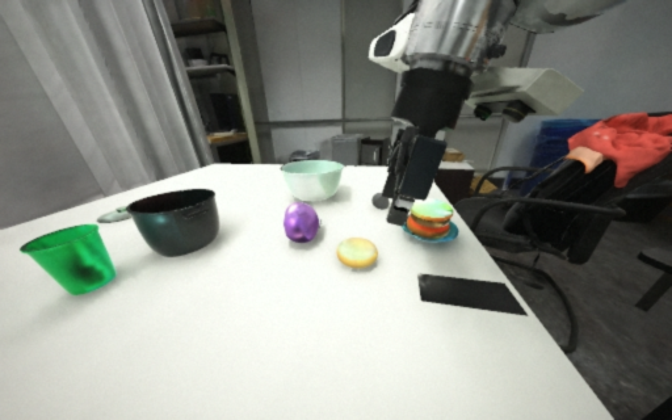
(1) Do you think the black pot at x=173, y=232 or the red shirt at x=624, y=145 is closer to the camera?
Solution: the black pot
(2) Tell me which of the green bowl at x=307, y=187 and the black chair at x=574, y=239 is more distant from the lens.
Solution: the black chair
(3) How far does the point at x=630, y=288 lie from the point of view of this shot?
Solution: approximately 1.196 meters
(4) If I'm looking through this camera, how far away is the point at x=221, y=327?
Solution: approximately 0.216 meters
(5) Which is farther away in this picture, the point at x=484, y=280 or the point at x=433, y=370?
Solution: the point at x=484, y=280
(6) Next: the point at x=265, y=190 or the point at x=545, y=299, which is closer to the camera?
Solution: the point at x=265, y=190
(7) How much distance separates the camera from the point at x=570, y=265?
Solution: approximately 1.377 meters
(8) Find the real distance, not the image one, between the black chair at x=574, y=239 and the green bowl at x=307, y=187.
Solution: approximately 1.110 meters
